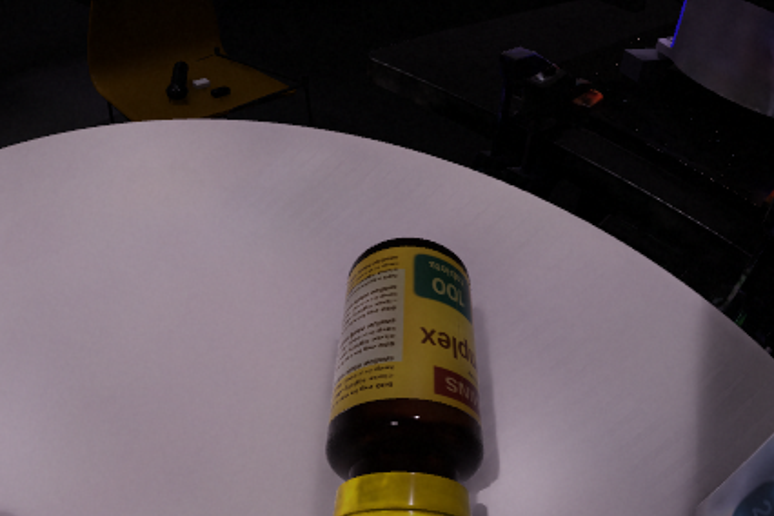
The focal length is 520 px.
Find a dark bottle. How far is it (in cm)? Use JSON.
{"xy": [420, 357], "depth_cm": 15.3}
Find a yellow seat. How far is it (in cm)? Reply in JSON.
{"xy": [138, 57], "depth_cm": 124.8}
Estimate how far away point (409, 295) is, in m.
0.171
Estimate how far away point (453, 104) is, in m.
0.428
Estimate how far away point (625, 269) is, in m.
0.253
